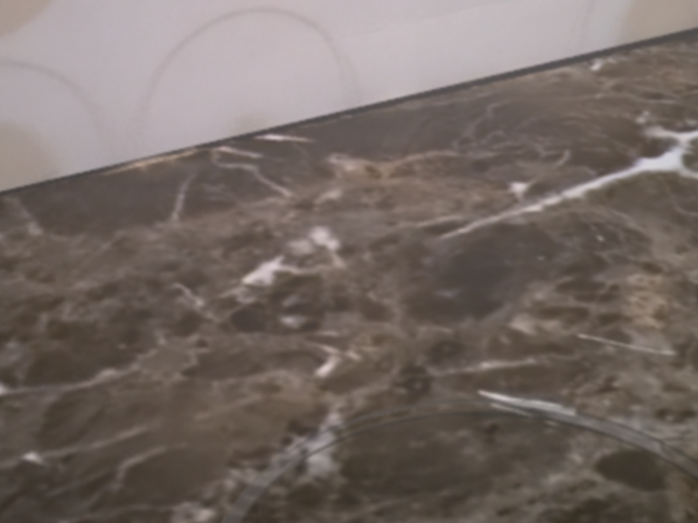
the spot at (x=179, y=478) camera range ... 31.9 centimetres
the spot at (x=130, y=88) camera range ... 51.1 centimetres
the spot at (x=189, y=427) camera range ... 33.7 centimetres
the spot at (x=481, y=132) camera range ... 49.6 centimetres
the spot at (x=319, y=366) camera range ... 36.1 centimetres
